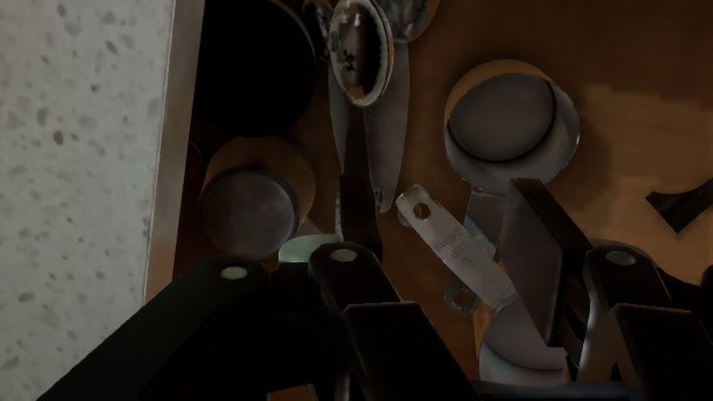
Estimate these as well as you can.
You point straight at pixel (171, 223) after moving 7 centimetres left and 2 centimetres down.
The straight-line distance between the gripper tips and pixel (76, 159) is 9 centimetres.
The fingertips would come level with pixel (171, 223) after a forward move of 4 centimetres.
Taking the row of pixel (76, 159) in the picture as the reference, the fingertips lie below it.
